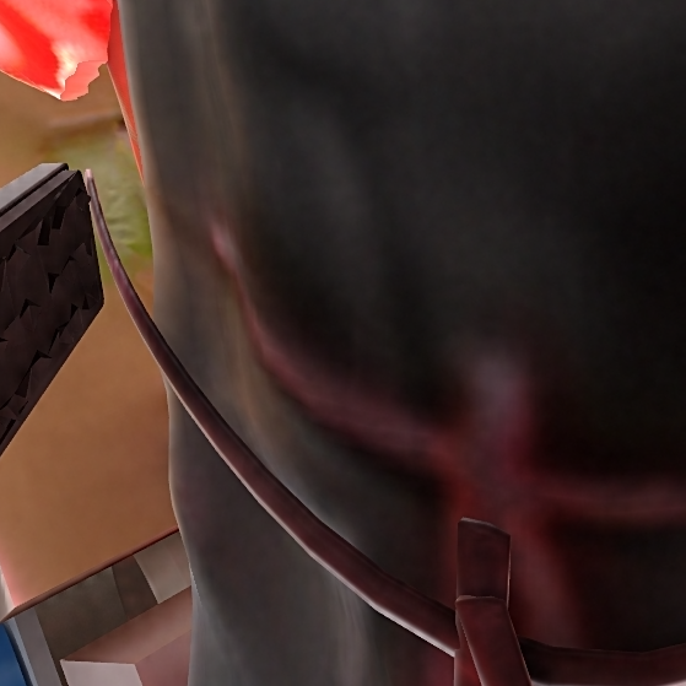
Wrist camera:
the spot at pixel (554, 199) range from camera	7.4 centimetres
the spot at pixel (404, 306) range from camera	8.9 centimetres
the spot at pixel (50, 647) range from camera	140.0 centimetres
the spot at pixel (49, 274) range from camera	8.1 centimetres
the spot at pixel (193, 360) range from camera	15.0 centimetres
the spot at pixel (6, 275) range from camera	7.1 centimetres
